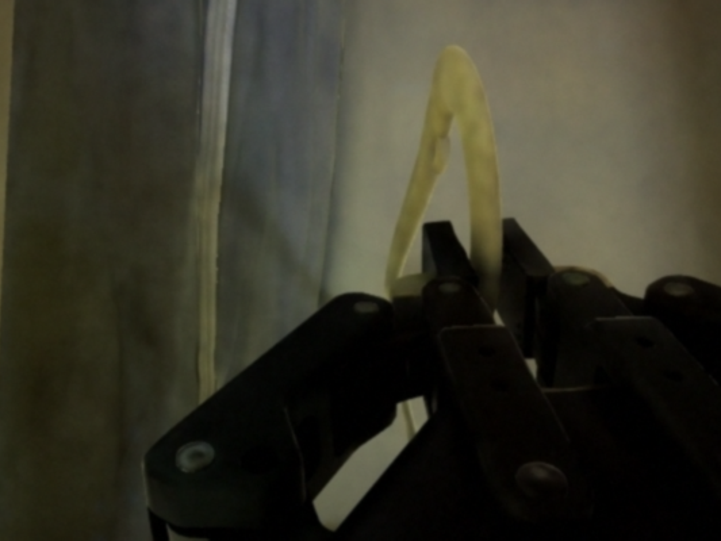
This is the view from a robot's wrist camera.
### Work out which of the spot at [624, 349] and the spot at [578, 261] is closer to the camera.
A) the spot at [624, 349]
B) the spot at [578, 261]
A)

### how far away is the spot at [6, 81] from the spot at [578, 261]
A) 205 millimeters
B) 337 millimeters
C) 553 millimeters
D) 125 millimeters
C)

### I'd like the distance from the camera to the spot at [20, 414].
A) 298 millimeters
B) 451 millimeters
C) 197 millimeters
D) 683 millimeters
A)

### So how far away from us is the spot at [549, 384] in this picture?
A) 65 millimeters
B) 281 millimeters
C) 31 millimeters
D) 135 millimeters
D)

